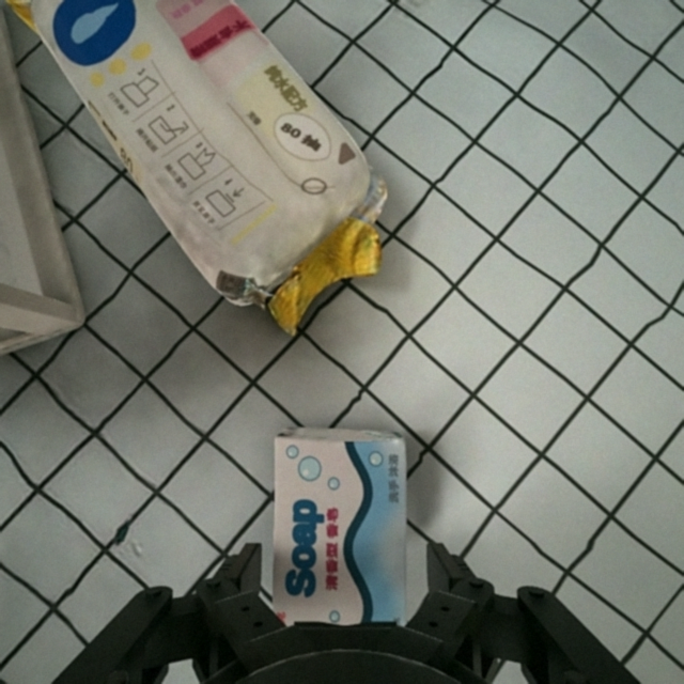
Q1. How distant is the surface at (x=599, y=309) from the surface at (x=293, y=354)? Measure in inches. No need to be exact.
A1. About 7 in, straight-line.

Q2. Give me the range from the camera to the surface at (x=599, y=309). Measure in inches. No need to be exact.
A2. Approximately 9 in.

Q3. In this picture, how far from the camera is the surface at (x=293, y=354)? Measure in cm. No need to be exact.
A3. The camera is 22 cm from the surface at (x=293, y=354).

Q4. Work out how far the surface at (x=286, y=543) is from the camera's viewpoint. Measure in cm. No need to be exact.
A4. About 17 cm from the camera.

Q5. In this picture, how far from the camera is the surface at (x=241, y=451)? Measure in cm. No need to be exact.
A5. 21 cm, roughly.

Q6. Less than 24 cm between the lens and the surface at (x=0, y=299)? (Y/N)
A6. Y

